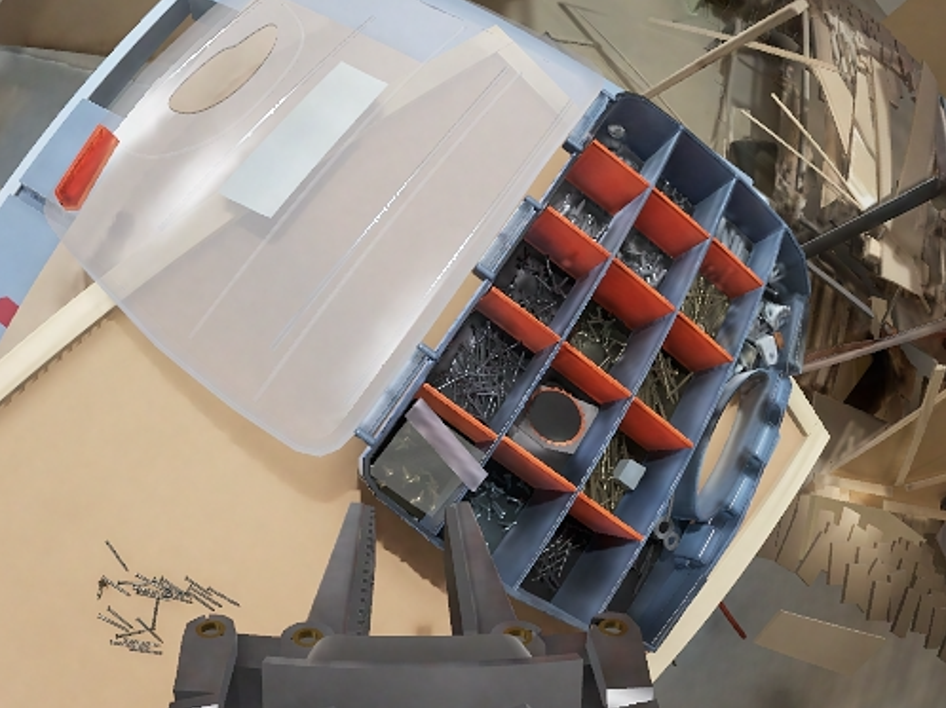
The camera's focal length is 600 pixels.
In the plane normal to the approach direction, the tool must move to align with the organizer box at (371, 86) by 2 centimeters to the left and 18 centimeters up.
Aligning the TCP with the point at (567, 202) requires a shift to the right.
To aim the arm at the point at (625, 316), jog it 13 centimeters to the right and 4 centimeters up.
In the gripper's frame, the point at (139, 657) sits relative to its pointing line, up or down, at 13 centimeters down.
The side-to-side move that centers the gripper on the point at (139, 657) is 15 centimeters to the left.
